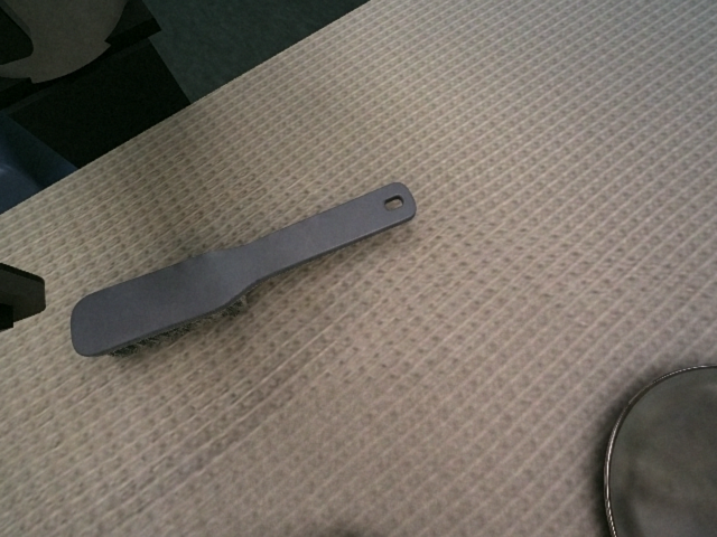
**Question:** I want to know how far the grey brush at x=165, y=297 is from the camera. (Unit: inches) Number only.
**Answer:** 7.8

**Question:** Find which of the point at x=176, y=423 and the point at x=72, y=26 lies farther from the camera.
**Answer:** point at x=72, y=26

**Question:** Distance of the point at x=510, y=242 from the lens (inches)? Number only.
**Answer:** 9.0

**Question:** Let me know the depth of the point at x=503, y=153. (Unit: inches) Number only.
**Answer:** 9.9

**Question:** Estimate how far from the lens the point at x=29, y=65 is. (Unit: inches) Number only.
**Answer:** 11.5

**Question:** depth from camera for the point at x=33, y=455
(Unit: inches) Number only.
**Answer:** 7.9

**Question:** I want to know how far the point at x=649, y=338 is from the camera. (Unit: inches) Number only.
**Answer:** 7.9

